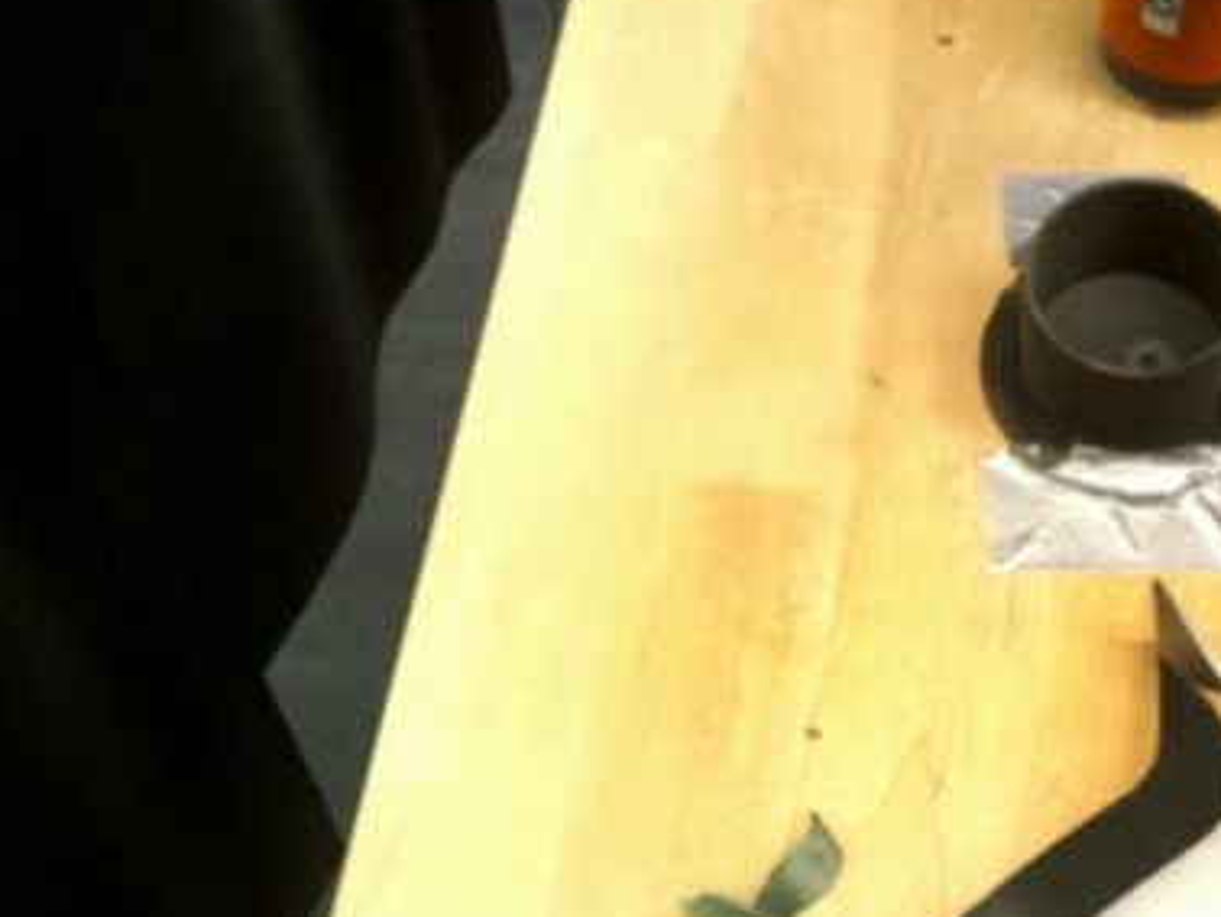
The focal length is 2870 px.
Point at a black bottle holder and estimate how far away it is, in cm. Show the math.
Position in the image: (1161, 241)
Edges: (1104, 181), (1137, 456)
Size in pixels = √((1137 − 1104)² + (456 − 181)²) = 277 px
Physical size ≈ 9.9 cm
Distance from the camera = focal length × physical size / size in pixels = 2870 × 9.9 / 277 = 102.6 cm
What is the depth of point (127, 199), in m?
1.480
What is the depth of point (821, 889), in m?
0.969
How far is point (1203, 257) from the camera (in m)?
1.031
